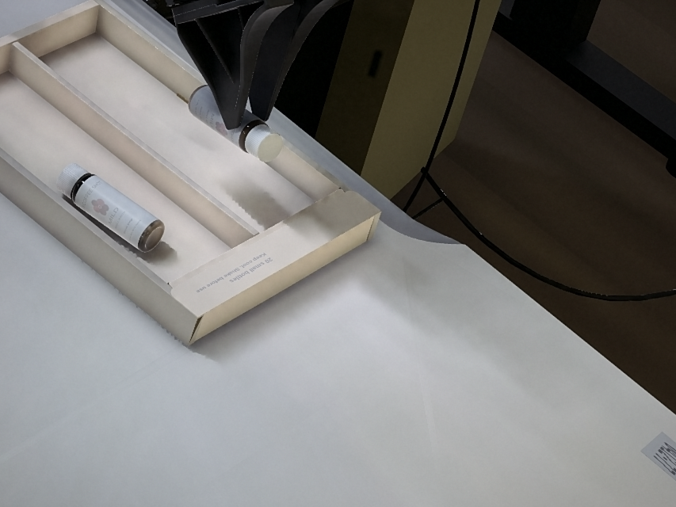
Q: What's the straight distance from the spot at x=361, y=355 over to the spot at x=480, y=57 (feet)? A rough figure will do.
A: 4 ft.
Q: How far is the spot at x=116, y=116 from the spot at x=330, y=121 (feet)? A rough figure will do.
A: 3 ft.
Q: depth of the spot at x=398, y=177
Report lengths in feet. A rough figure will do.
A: 9 ft.
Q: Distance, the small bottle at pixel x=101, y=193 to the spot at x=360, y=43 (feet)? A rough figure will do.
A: 3 ft.
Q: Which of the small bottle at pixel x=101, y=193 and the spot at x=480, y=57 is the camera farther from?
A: The spot at x=480, y=57.
